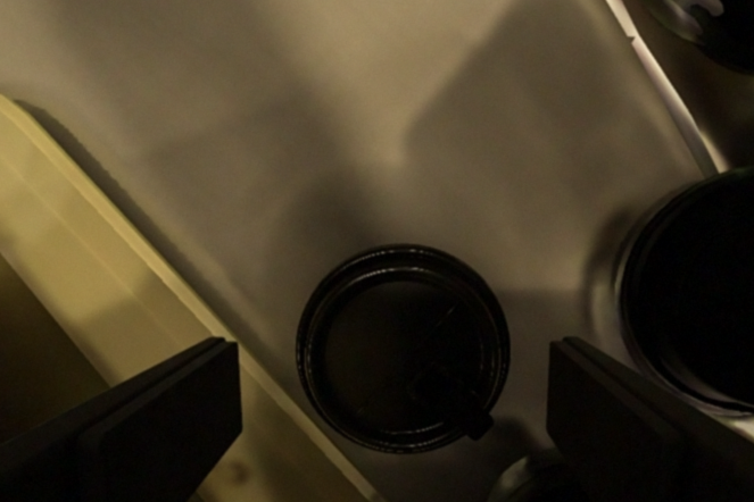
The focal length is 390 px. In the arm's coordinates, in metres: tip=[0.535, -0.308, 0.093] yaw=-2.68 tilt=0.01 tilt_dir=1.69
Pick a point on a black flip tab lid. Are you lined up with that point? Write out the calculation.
Black flip tab lid: at (377, 371)
Where the gripper would land: (401, 317)
Error right in the picture ≈ -0.010 m
Error up in the picture ≈ -0.023 m
Picture right, in the arm's axes = (cos(yaw), sin(yaw)) = (cos(-2.68), sin(-2.68)) = (-0.895, -0.445)
Picture up, in the arm's axes = (-sin(yaw), cos(yaw)) = (0.445, -0.895)
Move = error right × picture right + error up × picture up = -0.010 × (-0.895, -0.445) + (-0.023) × (0.445, -0.895) = (-0.001, 0.025) m
Target = tip + move = (0.535, -0.308) + (-0.001, 0.025) = (0.534, -0.283) m
Distance to move = √((-0.001)² + 0.025²) = 0.025 m
Lined up (within 0.02 m)? 0.025 ≥ 0.02, so no
